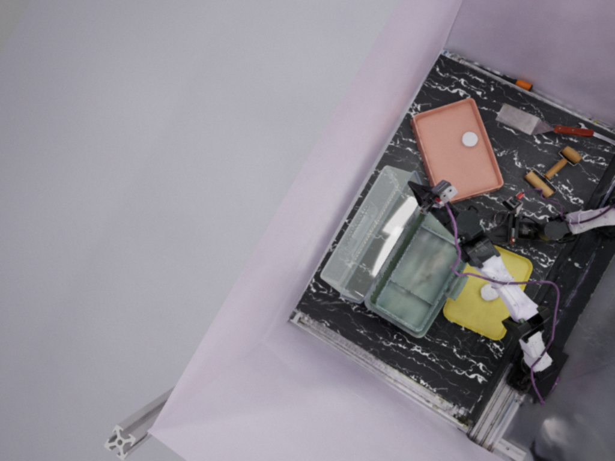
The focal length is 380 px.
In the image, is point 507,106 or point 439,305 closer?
point 439,305

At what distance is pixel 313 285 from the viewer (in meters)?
1.43

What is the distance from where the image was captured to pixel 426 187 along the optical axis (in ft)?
3.46

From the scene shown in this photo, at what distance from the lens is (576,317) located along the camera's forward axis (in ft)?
4.31

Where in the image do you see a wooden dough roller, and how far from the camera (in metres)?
(573, 157), 1.337 metres

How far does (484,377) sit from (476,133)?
0.87 m

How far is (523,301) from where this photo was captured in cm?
97.9

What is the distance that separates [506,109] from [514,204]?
40.0cm

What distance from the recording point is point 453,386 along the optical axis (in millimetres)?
1341

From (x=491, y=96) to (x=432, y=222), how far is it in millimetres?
567

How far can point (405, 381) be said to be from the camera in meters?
1.40

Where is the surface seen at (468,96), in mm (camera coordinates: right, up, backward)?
(598, 497, -1428)

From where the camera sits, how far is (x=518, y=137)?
1393mm

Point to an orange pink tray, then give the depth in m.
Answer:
[439, 122], 1.412 m

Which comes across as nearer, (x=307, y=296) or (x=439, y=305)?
(x=439, y=305)

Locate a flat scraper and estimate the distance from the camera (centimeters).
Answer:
(516, 114), 140.0 centimeters

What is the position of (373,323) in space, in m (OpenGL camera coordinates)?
(0.241, -0.339, -1.393)

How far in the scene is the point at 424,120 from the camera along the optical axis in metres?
1.42

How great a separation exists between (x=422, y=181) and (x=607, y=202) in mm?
620
